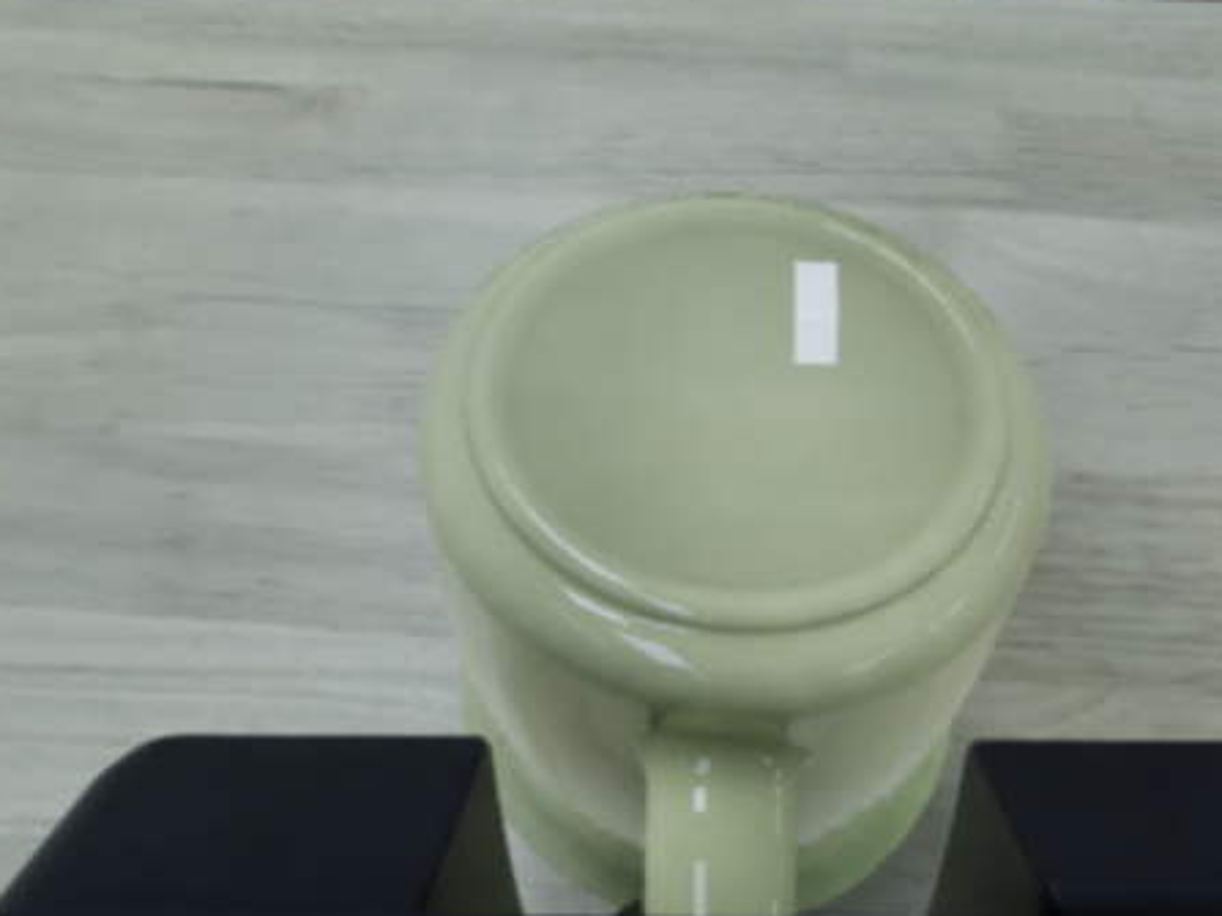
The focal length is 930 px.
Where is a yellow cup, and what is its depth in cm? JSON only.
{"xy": [753, 406], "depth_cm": 12.0}
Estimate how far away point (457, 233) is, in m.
0.310
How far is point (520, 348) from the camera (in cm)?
12.6
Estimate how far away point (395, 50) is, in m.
0.365
